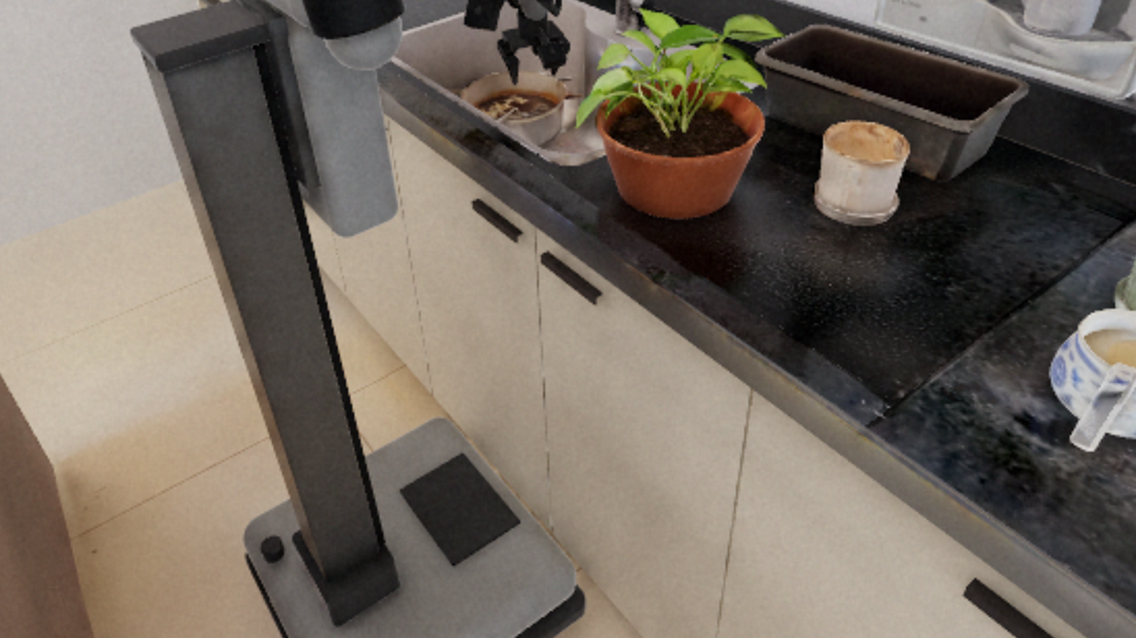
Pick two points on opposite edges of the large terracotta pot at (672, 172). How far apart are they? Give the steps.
True size ≈ 24.3 cm
Opposite edges: (632, 205), (711, 31)
Size in pixels = √((711 − 632)² + (205 − 31)²) = 191 px
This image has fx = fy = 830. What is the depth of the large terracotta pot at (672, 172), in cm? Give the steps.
Depth = focal length × true size ÷ size in pixels = 830 × 24.3 ÷ 191 = 105.6 cm
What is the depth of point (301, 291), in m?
1.082
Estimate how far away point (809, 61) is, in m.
1.320
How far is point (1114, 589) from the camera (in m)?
0.625
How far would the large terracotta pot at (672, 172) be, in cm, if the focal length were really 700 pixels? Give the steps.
Depth = focal length × true size ÷ size in pixels = 700 × 24.3 ÷ 191 = 89.1 cm
